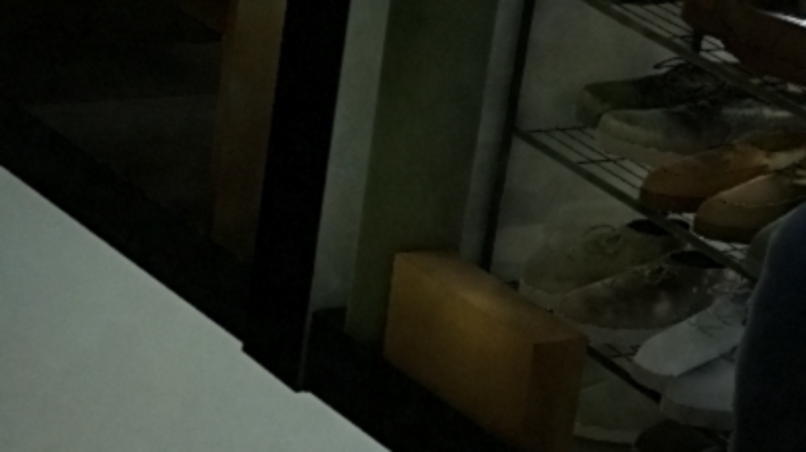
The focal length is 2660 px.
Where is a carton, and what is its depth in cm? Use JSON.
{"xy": [455, 306], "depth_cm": 306.4}
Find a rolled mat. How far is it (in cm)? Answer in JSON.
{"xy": [403, 182], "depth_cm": 313.2}
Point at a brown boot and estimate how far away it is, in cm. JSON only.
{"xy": [783, 30], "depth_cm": 296.6}
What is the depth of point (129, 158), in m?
3.984
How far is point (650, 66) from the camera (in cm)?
346.1
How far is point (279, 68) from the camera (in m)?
3.256
